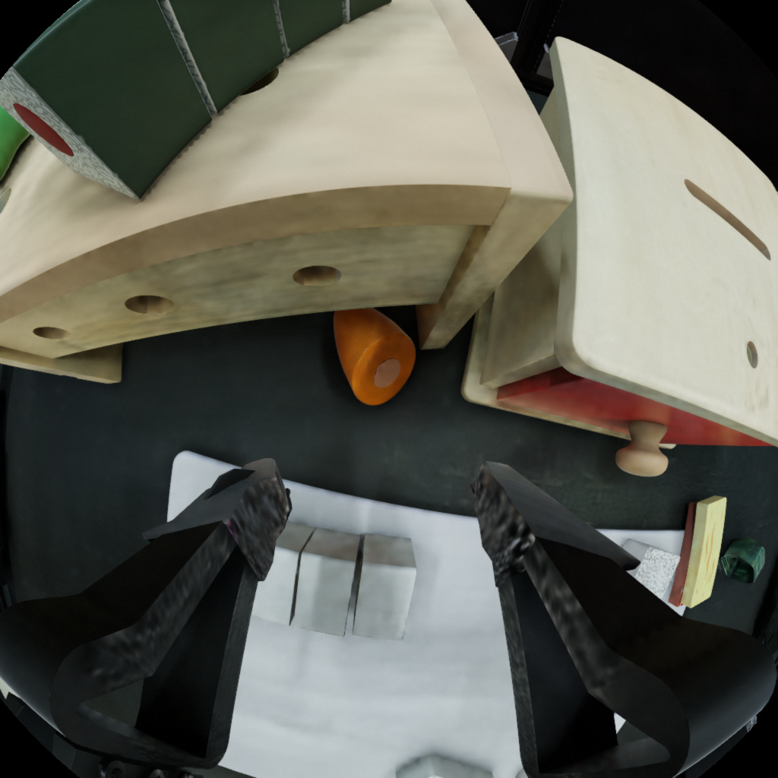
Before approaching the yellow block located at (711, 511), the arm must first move 206 mm right and 71 mm down.
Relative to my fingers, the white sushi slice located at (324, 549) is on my left.
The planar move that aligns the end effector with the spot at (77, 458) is 206 mm left and 53 mm down.
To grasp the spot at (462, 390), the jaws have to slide right.
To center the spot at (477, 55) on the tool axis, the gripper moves 22 mm right and 104 mm up.
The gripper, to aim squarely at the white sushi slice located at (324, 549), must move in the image down.
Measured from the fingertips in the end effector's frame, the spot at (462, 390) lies 38 mm right, 14 mm down and 78 mm forward.
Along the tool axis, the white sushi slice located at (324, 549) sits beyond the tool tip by 15 mm.
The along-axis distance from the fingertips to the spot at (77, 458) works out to 53 mm.
